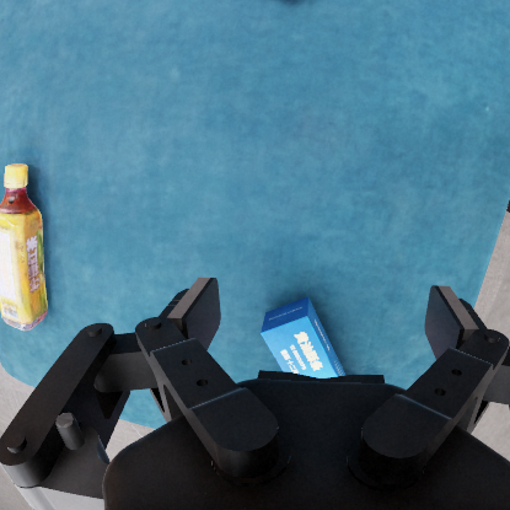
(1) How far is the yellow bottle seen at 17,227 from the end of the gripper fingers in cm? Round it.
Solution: 40
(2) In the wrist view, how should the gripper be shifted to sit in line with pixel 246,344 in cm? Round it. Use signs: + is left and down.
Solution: [9, 18]
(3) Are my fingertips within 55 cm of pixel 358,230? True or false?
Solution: true
